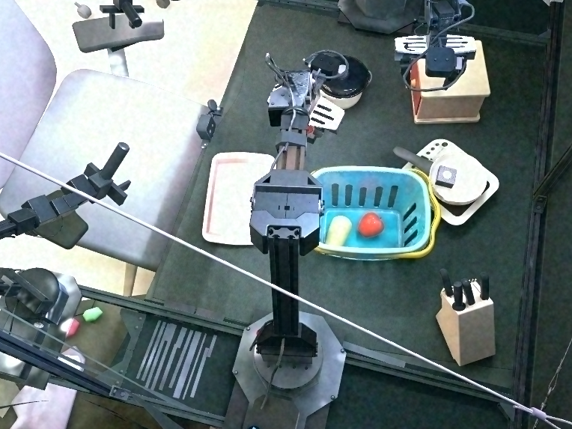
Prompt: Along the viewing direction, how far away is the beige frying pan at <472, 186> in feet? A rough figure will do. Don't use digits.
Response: Four feet.

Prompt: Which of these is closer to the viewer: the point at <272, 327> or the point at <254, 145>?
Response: The point at <272, 327>.

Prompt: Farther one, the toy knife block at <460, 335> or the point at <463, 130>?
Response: The point at <463, 130>.

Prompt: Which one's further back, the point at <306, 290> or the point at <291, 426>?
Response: The point at <306, 290>.

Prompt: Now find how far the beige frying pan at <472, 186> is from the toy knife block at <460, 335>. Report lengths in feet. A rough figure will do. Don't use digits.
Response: One foot.

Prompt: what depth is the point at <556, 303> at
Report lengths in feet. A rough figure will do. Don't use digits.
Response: Three feet.

